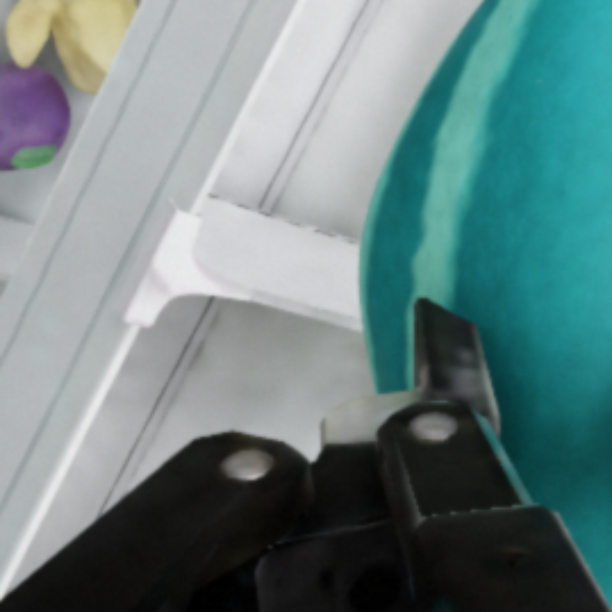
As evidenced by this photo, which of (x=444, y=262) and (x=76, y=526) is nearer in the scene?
(x=444, y=262)

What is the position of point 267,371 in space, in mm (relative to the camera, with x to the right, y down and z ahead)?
(-16, 28, 548)

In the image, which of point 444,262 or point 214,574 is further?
point 444,262

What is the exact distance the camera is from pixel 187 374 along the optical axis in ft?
1.75

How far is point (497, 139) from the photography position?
0.15 metres

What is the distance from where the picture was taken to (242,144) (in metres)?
0.49

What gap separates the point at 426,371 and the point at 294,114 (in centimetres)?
35.4

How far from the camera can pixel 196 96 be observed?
40.3cm

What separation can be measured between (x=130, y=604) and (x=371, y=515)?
0.03 metres

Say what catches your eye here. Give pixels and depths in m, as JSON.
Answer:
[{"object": "purple eggplant plush toy", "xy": [5, 133], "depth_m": 0.742}]

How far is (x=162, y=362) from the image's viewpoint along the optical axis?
527 mm

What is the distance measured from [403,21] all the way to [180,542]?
1.309 ft

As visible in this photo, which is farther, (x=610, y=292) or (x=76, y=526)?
(x=76, y=526)

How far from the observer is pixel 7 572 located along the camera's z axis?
0.43m

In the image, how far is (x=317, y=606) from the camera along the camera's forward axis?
12.5cm

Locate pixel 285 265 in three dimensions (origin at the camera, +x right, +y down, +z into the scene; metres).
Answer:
(-0.007, -0.014, 0.450)

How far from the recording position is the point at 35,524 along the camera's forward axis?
0.43 m

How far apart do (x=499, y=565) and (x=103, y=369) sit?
324mm
